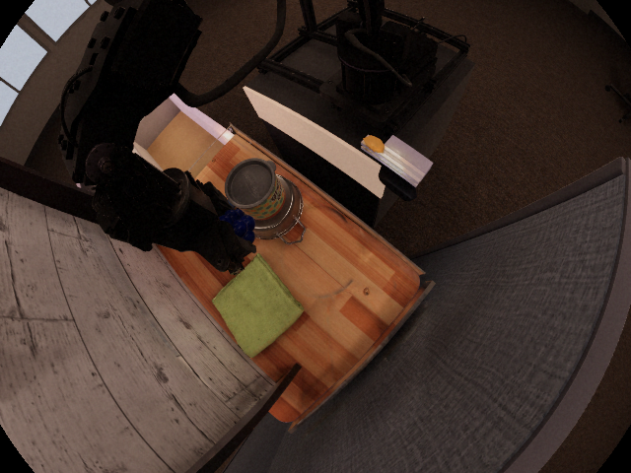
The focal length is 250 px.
Measured from the camera, the green cloth at (x=262, y=300) is 329 millimetres away.
The silver metal pot at (x=270, y=231) sits 337 millimetres from the camera.
Looking through the camera, the point at (x=299, y=197) is about 358 millimetres away.
Measured from the camera, the point at (x=298, y=189) sits behind the point at (x=227, y=230) by 173 millimetres.
From the lens, the point at (x=386, y=251) is about 329 millimetres away.
The distance from the camera to the point at (x=180, y=226) is 163 millimetres.
